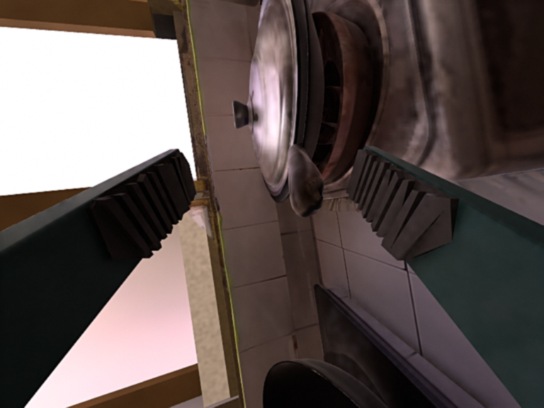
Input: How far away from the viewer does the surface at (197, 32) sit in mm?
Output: roughly 403 millimetres
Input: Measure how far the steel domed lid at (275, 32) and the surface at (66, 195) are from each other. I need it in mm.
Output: roughly 653 millimetres
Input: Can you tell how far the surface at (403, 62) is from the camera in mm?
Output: roughly 135 millimetres
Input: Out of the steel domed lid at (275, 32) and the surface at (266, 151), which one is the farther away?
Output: the surface at (266, 151)
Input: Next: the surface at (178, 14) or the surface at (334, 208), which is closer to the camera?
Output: the surface at (334, 208)
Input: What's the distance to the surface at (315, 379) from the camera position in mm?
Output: roughly 297 millimetres
